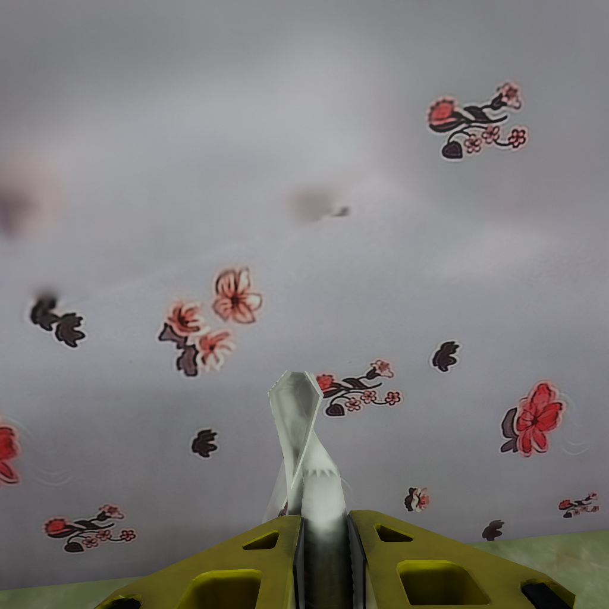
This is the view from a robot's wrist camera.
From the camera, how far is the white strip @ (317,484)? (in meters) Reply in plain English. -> The z-distance from the camera to the white strip @ (317,484) is 0.087 m.
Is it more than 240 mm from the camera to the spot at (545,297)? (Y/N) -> Y
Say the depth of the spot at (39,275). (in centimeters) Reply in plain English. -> Seen from the camera, the spot at (39,275) lies at a depth of 46.9 cm.
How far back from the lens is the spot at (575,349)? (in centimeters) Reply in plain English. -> From the viewpoint of this photo, the spot at (575,349) is 57.2 cm away.
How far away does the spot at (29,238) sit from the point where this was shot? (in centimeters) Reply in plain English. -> The spot at (29,238) lies at roughly 45.6 cm from the camera.
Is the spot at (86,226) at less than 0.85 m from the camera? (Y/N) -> Y
